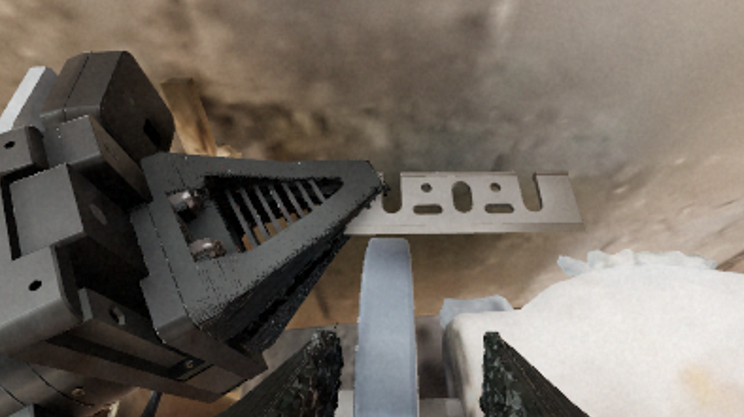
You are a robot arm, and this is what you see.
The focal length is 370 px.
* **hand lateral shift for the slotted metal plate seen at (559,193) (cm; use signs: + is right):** +6.0
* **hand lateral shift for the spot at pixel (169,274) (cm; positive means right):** -6.8
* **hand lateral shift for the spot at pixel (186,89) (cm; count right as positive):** -13.2
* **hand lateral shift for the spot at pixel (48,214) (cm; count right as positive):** -8.4
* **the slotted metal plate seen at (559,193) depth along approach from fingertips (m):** 0.073
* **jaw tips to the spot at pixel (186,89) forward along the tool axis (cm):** 15.5
